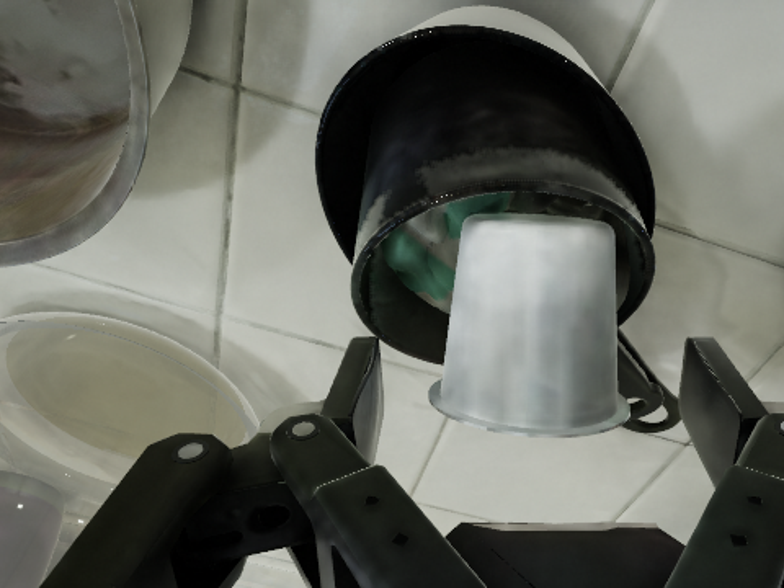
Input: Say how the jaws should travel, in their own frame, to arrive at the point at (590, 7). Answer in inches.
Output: Right: 0.7 in, then up: 3.3 in, then forward: 2.0 in
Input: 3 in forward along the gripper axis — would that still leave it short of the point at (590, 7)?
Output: No
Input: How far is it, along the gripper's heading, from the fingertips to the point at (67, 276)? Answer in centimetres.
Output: ~10.8 cm
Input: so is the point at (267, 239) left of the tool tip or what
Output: Yes
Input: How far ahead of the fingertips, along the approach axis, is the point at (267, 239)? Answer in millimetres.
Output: ~92 mm
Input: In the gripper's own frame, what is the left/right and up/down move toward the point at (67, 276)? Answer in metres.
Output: Left: 0.187 m, then down: 0.020 m
